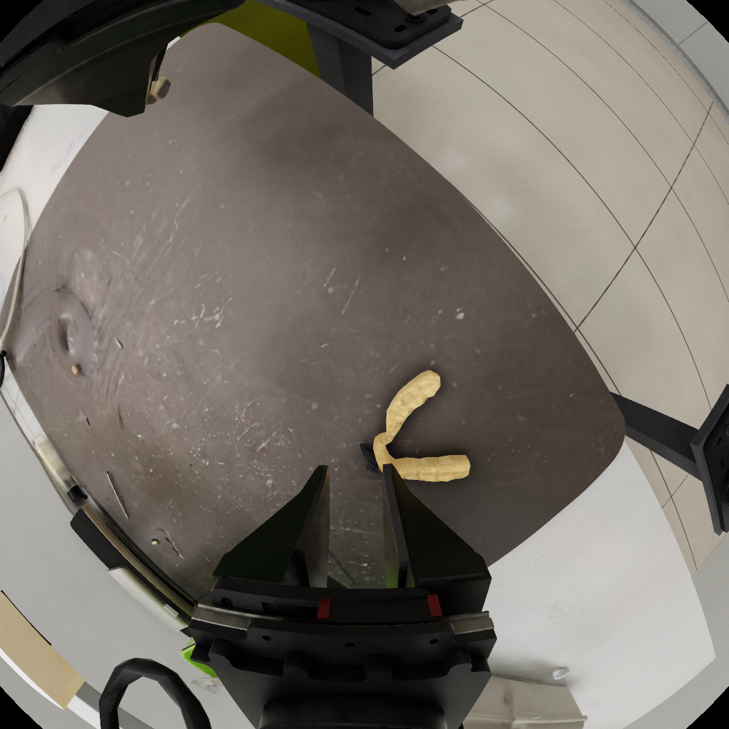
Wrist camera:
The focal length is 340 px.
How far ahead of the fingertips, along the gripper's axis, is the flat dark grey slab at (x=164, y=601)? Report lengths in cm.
approximately 3.6cm
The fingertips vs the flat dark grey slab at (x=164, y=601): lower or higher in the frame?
higher
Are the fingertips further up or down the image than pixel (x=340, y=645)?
up
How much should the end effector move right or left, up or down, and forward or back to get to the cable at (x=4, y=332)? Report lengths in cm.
35.3cm left, 8.4cm up, 5.1cm forward
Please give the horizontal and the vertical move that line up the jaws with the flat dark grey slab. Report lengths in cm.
18.4cm left, 17.1cm down
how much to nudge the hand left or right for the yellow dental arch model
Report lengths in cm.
3.0cm right
